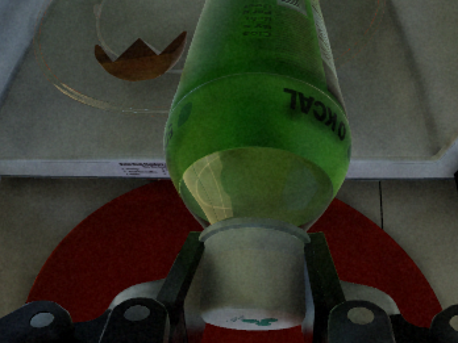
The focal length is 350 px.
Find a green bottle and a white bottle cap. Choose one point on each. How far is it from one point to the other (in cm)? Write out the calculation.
Green bottle: pixel (280, 125), depth ≈ 9.1 cm
White bottle cap: pixel (255, 297), depth ≈ 7.5 cm
Offset across the image ≈ 4.1 cm
Depth offset = 9.1 - 7.5 = 1.6 cm
Total distance = √(offset across the image² + depth offset²) = √(4.1² + 1.6²) = 4.4 cm
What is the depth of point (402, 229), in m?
0.273
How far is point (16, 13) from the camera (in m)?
0.276
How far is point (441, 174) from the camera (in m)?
0.260
